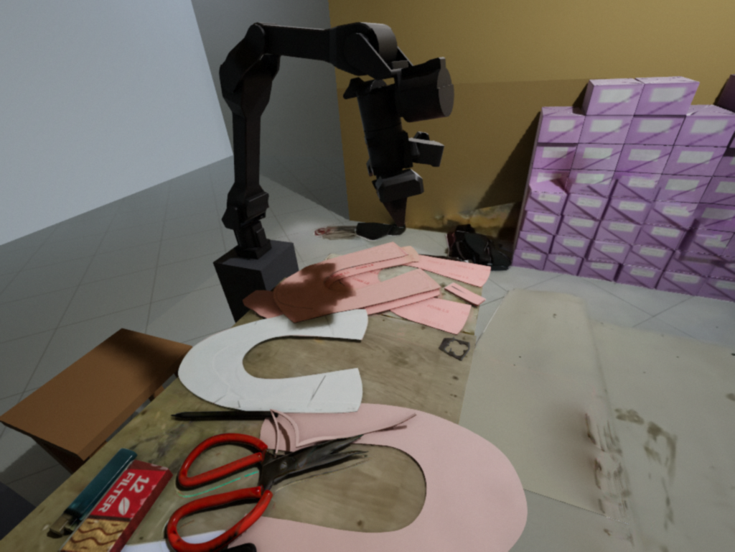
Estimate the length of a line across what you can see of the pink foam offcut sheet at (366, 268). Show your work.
Physical size ≈ 19.8 cm
Opposite edges: (325, 282), (407, 256)
Size in pixels = √((407 - 325)² + (282 - 256)²) = 86 px
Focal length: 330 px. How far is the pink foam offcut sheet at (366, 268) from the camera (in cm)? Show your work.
Depth = focal length · physical size / size in pixels = 330 · 19.8 / 86 = 76.0 cm
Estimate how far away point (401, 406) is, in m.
0.433
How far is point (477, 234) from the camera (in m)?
1.925
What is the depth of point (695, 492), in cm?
85.3
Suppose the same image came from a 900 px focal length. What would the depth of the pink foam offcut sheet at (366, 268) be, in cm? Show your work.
Depth = focal length · physical size / size in pixels = 900 · 19.8 / 86 = 207.2 cm
